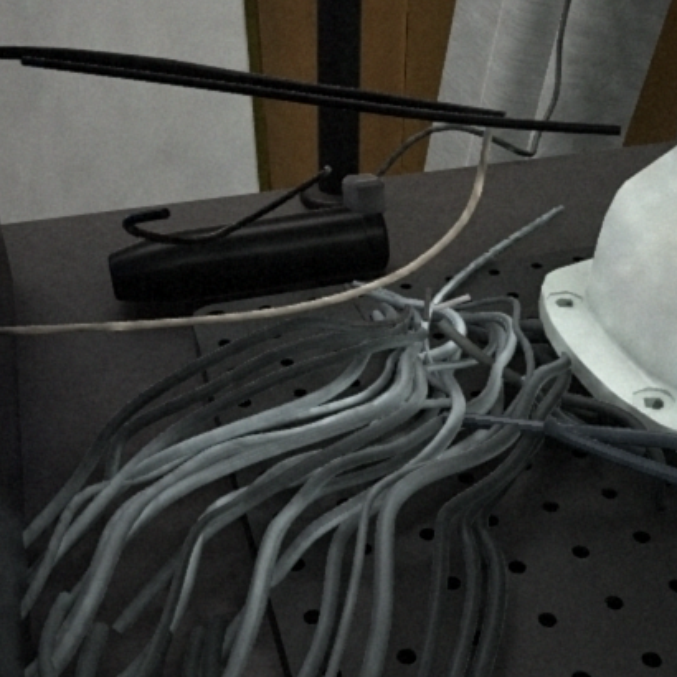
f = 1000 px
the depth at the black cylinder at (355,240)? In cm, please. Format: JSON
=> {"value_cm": 54.5}
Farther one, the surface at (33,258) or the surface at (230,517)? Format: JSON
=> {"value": "surface at (33,258)"}
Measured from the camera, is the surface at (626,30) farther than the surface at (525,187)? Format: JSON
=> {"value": true}
